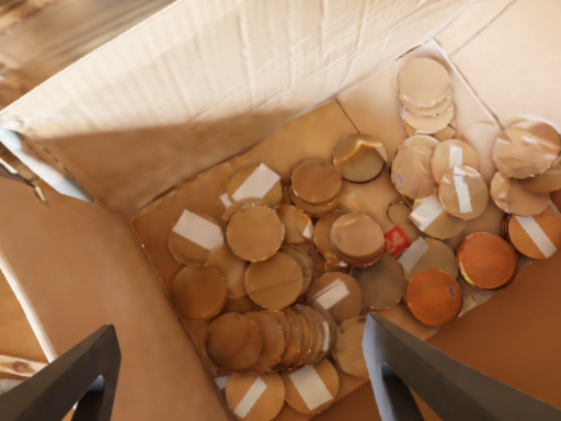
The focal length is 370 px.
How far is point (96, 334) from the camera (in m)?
0.101
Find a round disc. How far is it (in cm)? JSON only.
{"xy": [531, 237], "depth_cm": 32.7}
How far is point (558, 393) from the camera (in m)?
0.203
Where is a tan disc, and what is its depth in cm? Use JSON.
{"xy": [282, 274], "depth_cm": 31.8}
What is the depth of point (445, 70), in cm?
35.2
